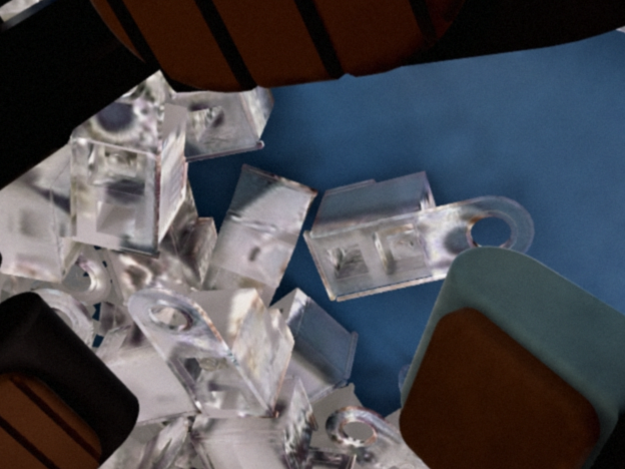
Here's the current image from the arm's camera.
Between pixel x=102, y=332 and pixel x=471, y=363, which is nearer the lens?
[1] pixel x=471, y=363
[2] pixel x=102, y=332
1
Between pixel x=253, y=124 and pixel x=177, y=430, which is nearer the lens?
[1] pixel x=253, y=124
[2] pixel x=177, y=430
1
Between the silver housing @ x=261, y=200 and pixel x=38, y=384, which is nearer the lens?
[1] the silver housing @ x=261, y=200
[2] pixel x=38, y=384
2
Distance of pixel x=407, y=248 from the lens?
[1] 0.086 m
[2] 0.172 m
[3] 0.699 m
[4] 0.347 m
2
